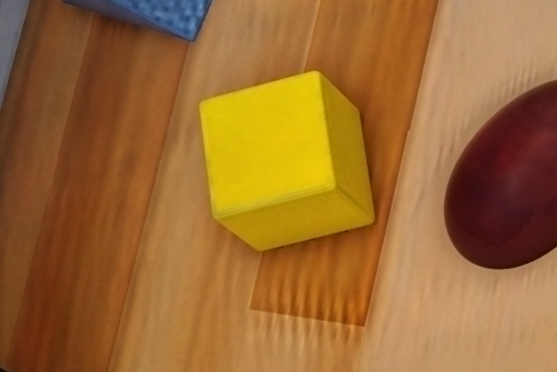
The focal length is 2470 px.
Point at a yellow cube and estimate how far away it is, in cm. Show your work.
Position in the image: (287, 140)
Endpoints: (266, 83), (304, 240)
Apparent size = √((304 - 266)² + (240 - 83)²) = 162 px
Real size ≈ 3.9 cm
Distance from the camera = focal length × real size / apparent size = 2470 × 3.9 / 162 = 59.5 cm
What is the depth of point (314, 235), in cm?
57.0
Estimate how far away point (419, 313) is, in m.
0.559
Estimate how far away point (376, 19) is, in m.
0.586
